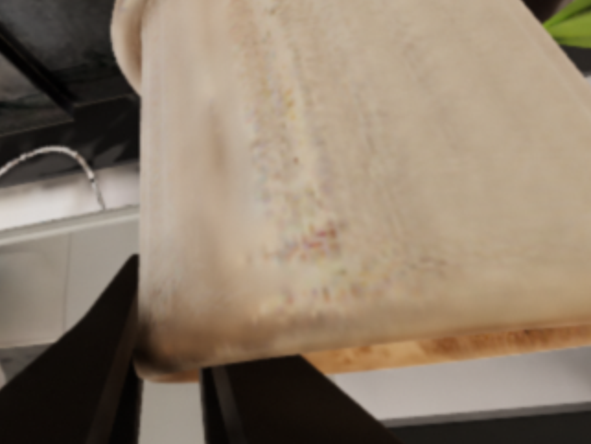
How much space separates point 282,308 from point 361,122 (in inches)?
1.03

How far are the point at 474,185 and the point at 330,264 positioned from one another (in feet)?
0.063

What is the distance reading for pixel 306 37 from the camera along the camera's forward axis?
0.071 meters

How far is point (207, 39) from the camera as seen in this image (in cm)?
7.9

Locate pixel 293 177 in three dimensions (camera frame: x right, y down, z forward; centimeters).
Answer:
(-0.1, -0.7, 6.5)

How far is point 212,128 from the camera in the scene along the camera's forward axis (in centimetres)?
7.2

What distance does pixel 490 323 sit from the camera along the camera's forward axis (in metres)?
0.057

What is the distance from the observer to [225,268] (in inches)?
2.56

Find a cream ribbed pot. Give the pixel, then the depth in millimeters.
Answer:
[293,192], 64 millimeters

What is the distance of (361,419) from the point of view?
0.202 feet

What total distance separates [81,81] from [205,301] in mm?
544

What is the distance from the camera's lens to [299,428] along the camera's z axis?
0.059 meters

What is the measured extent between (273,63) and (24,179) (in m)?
0.588

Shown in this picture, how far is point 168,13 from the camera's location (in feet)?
0.294

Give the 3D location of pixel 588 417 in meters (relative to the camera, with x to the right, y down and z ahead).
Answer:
(0.208, 0.133, 0.470)
